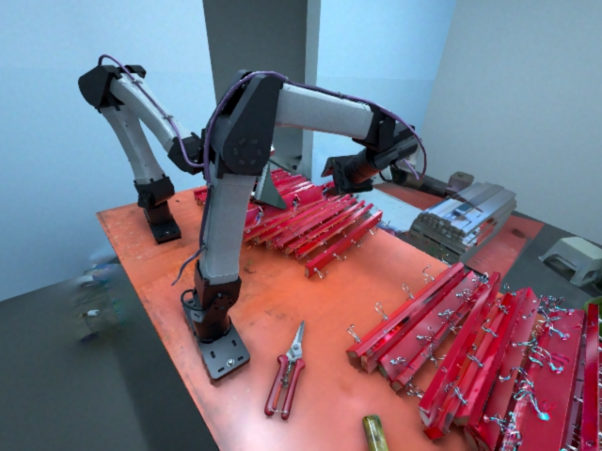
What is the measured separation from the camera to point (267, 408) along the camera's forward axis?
1.396ft

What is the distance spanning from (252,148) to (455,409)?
19.78 inches

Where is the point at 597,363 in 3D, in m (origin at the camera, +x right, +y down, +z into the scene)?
(0.480, 0.222, 0.381)

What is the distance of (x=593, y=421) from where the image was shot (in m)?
0.316

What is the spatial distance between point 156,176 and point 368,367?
28.31 inches

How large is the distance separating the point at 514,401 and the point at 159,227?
92.8cm

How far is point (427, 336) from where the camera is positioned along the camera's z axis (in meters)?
0.527

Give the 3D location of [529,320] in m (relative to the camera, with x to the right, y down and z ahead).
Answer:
(0.489, 0.203, 0.516)

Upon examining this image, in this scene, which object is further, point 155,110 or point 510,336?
point 155,110

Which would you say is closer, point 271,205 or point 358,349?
point 358,349

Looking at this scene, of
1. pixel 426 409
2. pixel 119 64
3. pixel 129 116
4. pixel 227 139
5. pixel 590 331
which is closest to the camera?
pixel 227 139

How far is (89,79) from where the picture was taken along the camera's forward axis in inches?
24.21

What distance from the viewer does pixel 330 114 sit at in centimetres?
39.2

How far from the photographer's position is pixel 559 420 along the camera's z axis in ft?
1.093

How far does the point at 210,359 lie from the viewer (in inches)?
18.94

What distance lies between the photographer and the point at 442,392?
0.402 metres

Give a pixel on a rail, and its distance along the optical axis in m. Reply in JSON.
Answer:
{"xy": [420, 332], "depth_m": 0.526}

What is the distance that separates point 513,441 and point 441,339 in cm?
17.2
